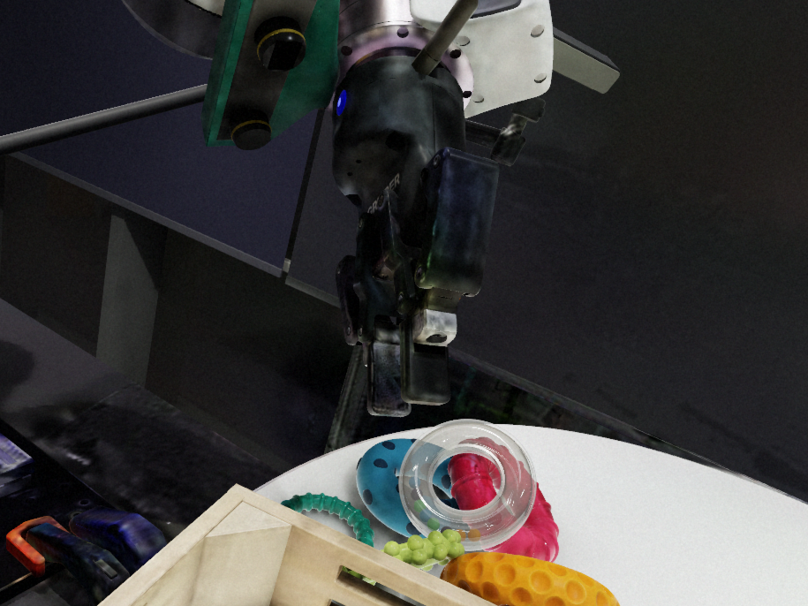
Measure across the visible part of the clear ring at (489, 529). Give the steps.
True size ≈ 8.2 cm
Opposite edges: (402, 461), (533, 505)
Size in pixels = √((533 − 402)² + (505 − 461)²) = 138 px
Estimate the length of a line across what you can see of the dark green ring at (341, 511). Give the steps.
True size ≈ 5.2 cm
Opposite edges: (296, 494), (372, 530)
Size in pixels = √((372 − 296)² + (530 − 494)²) = 84 px
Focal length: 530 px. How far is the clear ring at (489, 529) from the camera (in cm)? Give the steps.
Depth = focal length × true size / size in pixels = 530 × 8.2 / 138 = 31.5 cm
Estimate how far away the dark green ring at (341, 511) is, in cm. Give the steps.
Depth = focal length × true size / size in pixels = 530 × 5.2 / 84 = 32.8 cm
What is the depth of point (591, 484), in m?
0.486
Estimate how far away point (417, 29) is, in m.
0.266
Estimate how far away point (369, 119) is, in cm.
25.9
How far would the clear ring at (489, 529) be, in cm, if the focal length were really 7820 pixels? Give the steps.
Depth = focal length × true size / size in pixels = 7820 × 8.2 / 138 = 464.7 cm
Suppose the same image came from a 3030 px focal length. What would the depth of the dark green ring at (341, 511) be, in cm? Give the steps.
Depth = focal length × true size / size in pixels = 3030 × 5.2 / 84 = 187.6 cm
